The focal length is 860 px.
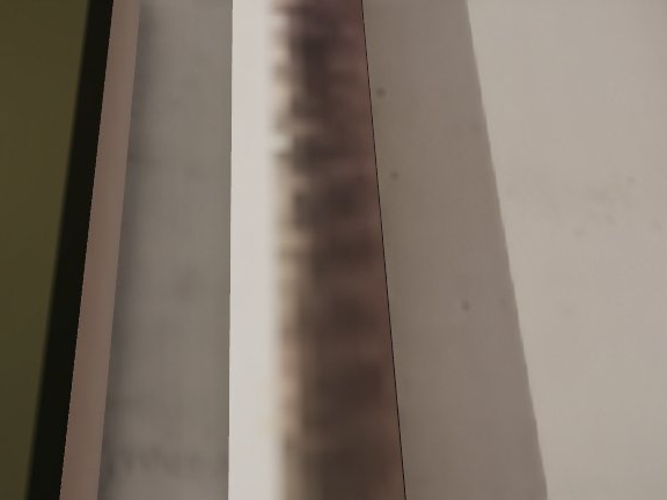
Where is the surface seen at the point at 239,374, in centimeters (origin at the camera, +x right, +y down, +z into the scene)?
(-2.4, 3.1, 21.4)

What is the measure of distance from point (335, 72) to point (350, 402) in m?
0.10

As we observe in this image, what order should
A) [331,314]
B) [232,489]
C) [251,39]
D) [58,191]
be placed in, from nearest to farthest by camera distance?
1. [232,489]
2. [331,314]
3. [58,191]
4. [251,39]

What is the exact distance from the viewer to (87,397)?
0.771ft

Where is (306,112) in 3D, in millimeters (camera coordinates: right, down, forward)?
(-8, -41, 254)

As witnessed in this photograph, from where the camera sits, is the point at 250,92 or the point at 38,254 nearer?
the point at 38,254

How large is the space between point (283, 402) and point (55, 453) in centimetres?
5.8

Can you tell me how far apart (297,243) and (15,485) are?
94 mm

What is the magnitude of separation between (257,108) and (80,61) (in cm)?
6.2

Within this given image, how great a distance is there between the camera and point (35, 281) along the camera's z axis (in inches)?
9.12

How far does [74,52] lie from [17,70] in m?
0.02

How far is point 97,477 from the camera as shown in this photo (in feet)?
0.81

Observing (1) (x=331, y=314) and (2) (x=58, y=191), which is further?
(2) (x=58, y=191)

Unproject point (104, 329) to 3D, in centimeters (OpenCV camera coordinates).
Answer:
(-7.0, 2.4, 25.9)

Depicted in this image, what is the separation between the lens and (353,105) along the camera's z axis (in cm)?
25.6

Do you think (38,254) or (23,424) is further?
(38,254)

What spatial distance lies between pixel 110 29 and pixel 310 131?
8.0 cm

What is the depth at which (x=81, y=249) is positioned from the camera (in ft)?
0.78

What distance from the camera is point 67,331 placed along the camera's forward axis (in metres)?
0.23

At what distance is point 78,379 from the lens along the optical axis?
0.23 meters

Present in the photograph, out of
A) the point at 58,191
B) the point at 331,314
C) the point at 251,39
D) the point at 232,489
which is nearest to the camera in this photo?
the point at 232,489

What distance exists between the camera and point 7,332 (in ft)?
0.74

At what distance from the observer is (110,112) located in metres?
0.27
